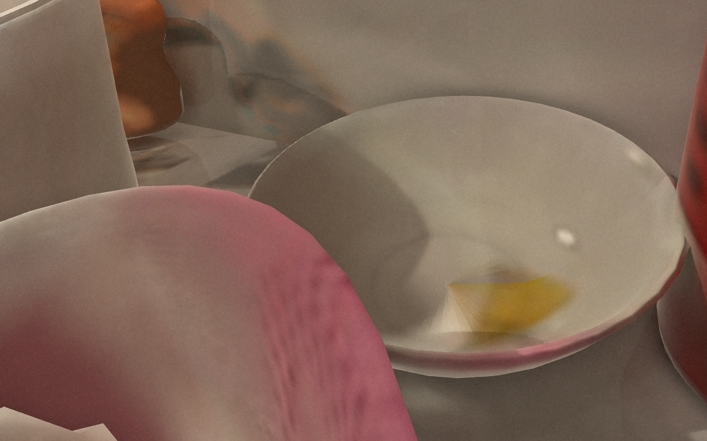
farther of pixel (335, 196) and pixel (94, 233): Pixel (335, 196)
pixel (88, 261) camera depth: 13.8cm
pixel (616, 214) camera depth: 19.9cm
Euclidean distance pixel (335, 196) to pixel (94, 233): 11.8cm
